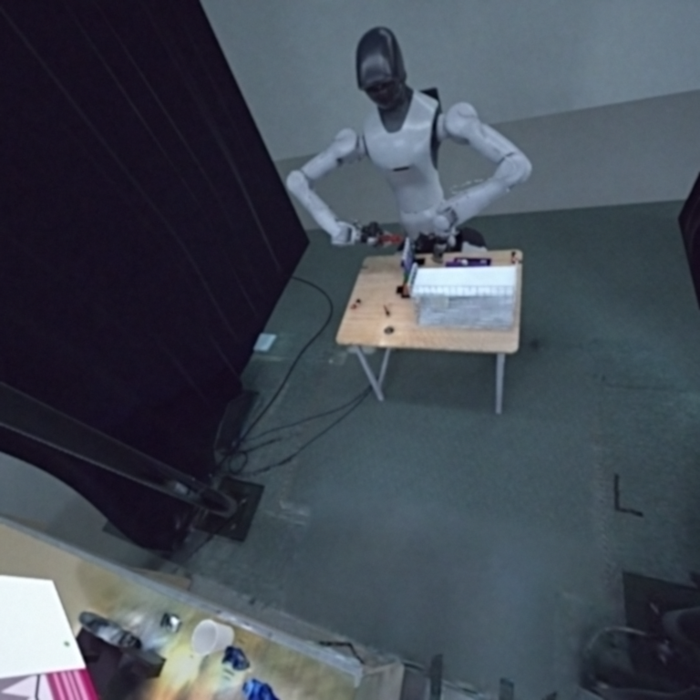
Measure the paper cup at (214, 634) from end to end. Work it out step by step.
Physical size ≈ 11.4 cm
Edge pixels: (192, 641), (232, 629)
Size in the image = sqrt((232 - 192)^2 + (641 - 629)^2) = 42 px
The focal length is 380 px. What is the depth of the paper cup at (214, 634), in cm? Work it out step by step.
Distance = focal length * physical size / size in the image = 380 * 11.4 / 42 = 103.1 cm
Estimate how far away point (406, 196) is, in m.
1.748
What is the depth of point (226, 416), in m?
2.427
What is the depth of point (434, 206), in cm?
180.4
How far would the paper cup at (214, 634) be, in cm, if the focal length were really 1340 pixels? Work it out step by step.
Distance = focal length * physical size / size in the image = 1340 * 11.4 / 42 = 363.7 cm
